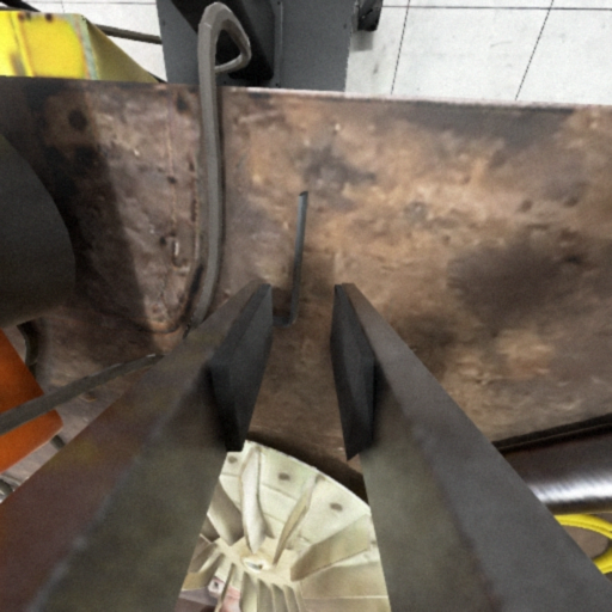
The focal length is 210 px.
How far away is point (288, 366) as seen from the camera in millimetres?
137

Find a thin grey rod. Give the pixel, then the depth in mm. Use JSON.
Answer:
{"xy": [304, 197], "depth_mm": 94}

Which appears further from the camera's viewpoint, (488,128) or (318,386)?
(318,386)

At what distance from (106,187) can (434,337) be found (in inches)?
7.38

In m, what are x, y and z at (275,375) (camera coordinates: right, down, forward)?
(-0.020, 0.047, 0.141)

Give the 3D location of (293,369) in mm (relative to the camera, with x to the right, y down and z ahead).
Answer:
(-8, 42, 137)

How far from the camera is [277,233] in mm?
104

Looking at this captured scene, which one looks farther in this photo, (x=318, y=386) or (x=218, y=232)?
(x=318, y=386)

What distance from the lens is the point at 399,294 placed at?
0.109m

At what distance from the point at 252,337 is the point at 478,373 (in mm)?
137

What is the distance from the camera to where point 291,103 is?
84 millimetres

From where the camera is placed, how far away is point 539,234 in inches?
3.56

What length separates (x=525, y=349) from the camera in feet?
0.366

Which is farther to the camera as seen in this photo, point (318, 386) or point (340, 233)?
point (318, 386)

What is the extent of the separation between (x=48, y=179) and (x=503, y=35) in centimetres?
129.8

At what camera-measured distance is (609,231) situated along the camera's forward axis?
87mm

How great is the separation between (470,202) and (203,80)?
0.376ft

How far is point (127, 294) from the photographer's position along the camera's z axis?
0.428ft
